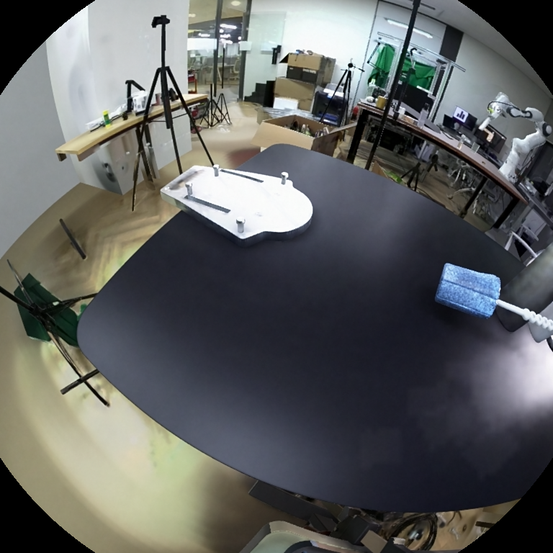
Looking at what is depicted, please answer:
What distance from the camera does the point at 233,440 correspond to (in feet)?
0.584

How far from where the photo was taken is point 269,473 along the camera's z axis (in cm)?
16.1

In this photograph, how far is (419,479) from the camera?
0.149m

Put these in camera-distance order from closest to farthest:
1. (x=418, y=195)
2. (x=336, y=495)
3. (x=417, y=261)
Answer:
1. (x=336, y=495)
2. (x=417, y=261)
3. (x=418, y=195)

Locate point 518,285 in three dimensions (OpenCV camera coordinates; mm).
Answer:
(450, 17, 250)

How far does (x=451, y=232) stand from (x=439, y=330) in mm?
311

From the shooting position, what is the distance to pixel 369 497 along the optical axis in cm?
14.3

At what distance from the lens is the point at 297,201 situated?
37.8 centimetres

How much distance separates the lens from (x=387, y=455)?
0.566ft

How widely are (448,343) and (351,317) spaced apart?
0.169m

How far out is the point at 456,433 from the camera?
18.0 centimetres

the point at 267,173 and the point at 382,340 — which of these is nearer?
the point at 382,340

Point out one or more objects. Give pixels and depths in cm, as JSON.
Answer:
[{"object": "silver metal plate", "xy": [220, 199], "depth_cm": 36.0}]

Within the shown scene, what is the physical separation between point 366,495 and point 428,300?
288mm

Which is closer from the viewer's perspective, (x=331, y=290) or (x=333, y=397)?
(x=333, y=397)

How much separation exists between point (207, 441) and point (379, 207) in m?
0.500

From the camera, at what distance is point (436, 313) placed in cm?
29.1

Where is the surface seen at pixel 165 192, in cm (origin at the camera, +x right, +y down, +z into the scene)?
(-20.4, -15.4, 36.4)
